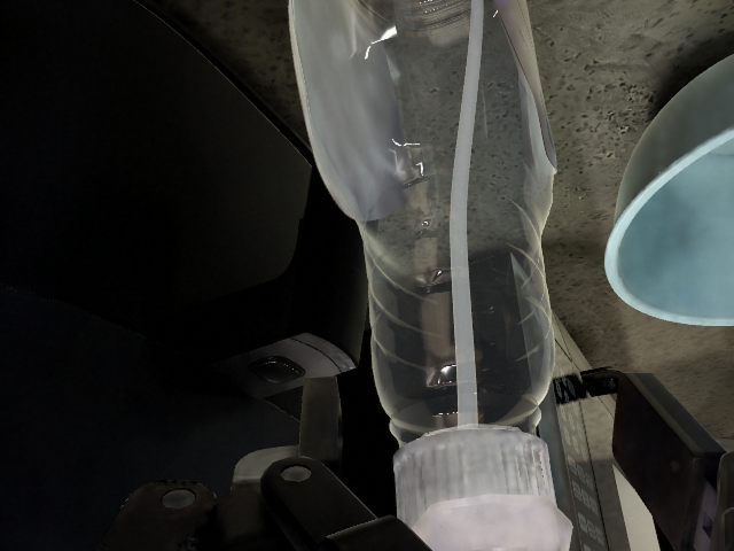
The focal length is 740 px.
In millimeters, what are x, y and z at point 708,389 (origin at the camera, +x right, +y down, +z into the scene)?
(321, 107, 691)

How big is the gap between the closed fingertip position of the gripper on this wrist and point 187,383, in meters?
0.12

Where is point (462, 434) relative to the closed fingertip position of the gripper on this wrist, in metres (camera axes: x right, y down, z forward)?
(-0.006, 0.001, -0.031)

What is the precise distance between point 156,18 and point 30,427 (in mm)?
175

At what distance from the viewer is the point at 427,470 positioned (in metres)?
0.14

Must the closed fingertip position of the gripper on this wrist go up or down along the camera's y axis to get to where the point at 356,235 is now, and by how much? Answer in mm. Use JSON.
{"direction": "up", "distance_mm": 44}

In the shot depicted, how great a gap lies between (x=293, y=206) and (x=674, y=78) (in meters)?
0.20

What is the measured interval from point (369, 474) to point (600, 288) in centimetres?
21.7

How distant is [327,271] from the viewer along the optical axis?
10.01 inches

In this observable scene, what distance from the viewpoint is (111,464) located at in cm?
21.5

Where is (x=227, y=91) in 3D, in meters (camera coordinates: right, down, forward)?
(-0.062, -0.081, 0.325)

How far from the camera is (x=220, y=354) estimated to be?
257mm

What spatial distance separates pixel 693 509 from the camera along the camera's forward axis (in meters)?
0.13

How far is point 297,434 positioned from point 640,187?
0.18 m

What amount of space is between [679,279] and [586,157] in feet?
0.28

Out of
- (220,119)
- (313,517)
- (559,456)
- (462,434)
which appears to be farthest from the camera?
(559,456)

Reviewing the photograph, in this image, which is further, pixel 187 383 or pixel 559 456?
pixel 559 456

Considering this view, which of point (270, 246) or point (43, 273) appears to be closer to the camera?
point (43, 273)

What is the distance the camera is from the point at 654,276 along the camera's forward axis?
397 millimetres

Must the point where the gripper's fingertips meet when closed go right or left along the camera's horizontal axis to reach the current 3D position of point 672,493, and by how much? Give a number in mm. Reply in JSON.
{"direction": "right", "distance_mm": 33}

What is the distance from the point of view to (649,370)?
649 millimetres

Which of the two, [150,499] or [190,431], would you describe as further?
[190,431]

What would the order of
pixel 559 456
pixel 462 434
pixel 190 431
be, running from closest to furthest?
pixel 462 434
pixel 190 431
pixel 559 456

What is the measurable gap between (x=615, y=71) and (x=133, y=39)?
0.730 ft

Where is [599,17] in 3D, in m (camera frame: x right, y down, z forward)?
(0.104, -0.115, 0.329)

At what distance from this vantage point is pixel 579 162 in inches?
16.19

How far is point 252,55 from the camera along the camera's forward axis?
13.37 inches
